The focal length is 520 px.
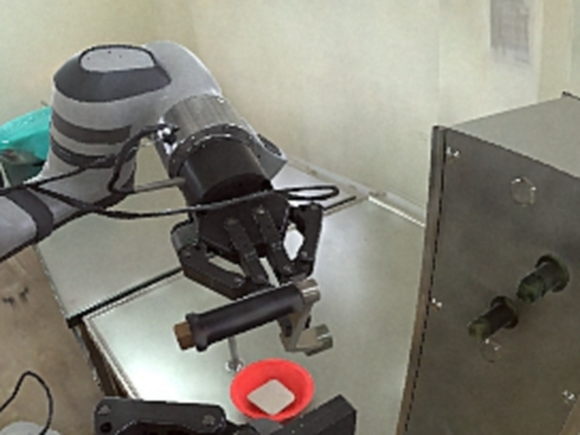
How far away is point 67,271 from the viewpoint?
63.22 inches

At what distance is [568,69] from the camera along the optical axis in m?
1.82

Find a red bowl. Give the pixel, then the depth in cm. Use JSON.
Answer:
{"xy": [303, 384], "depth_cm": 106.4}

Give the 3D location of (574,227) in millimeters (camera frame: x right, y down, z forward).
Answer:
(129, -2, 212)

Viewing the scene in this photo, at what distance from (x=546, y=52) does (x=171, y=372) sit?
1669 mm

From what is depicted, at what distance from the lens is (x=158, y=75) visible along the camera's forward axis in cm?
47.2

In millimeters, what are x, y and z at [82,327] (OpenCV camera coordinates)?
(-625, 319, 1438)

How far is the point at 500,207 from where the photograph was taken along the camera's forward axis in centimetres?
24.6

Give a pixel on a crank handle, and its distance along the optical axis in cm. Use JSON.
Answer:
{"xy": [259, 310], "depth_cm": 30.0}

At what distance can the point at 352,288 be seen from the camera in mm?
1433

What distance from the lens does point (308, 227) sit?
0.42 metres

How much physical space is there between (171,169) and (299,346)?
0.655 feet

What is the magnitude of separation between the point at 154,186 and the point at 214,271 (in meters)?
0.10

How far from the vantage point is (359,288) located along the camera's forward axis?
143.1 cm

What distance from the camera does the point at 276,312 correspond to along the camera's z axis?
1.000 feet

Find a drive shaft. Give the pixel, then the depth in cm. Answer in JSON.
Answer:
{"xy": [487, 323], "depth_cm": 24.5}

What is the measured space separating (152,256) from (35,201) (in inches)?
47.69
